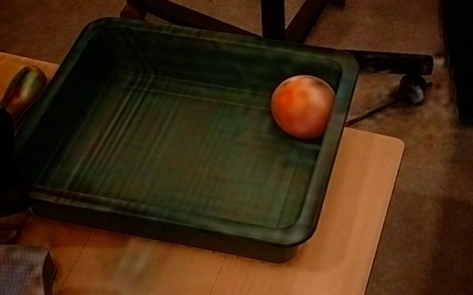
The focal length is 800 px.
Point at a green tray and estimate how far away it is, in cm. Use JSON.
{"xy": [159, 166], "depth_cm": 91.5}
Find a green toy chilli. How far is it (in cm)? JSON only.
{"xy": [26, 86], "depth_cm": 97.7}
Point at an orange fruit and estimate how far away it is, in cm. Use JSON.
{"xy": [297, 100], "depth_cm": 88.1}
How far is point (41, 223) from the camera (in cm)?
87.8
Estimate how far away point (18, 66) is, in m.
1.053
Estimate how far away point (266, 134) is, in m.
0.938
